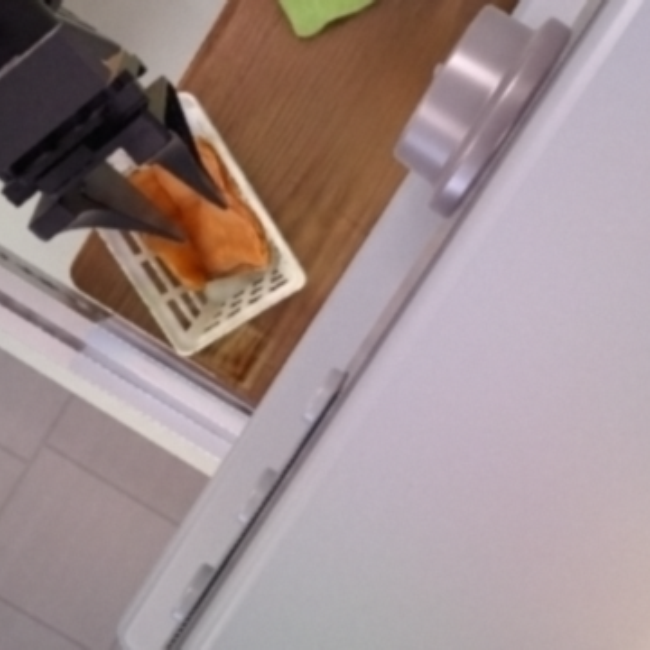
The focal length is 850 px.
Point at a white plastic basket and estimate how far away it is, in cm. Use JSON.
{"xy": [215, 295], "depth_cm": 61.9}
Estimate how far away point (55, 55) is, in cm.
31.6
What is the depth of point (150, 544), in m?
1.563
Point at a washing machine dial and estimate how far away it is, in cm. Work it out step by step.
Position in the image: (455, 112)
Edges: (421, 178), (524, 23)
Size in pixels = sqrt((524 - 421)^2 + (178 - 23)^2) = 186 px
Actual size: about 3.8 cm
Depth = focal length * actual size / size in pixels = 850 * 3.8 / 186 = 17.4 cm
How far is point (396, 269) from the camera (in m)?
0.236
